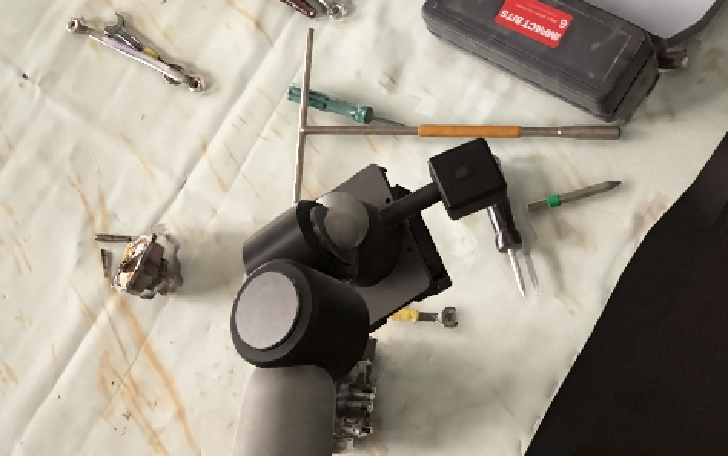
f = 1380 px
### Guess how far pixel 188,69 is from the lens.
1.4 m

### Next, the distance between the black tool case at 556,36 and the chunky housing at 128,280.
0.5 m

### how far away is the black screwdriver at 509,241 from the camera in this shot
1.2 m

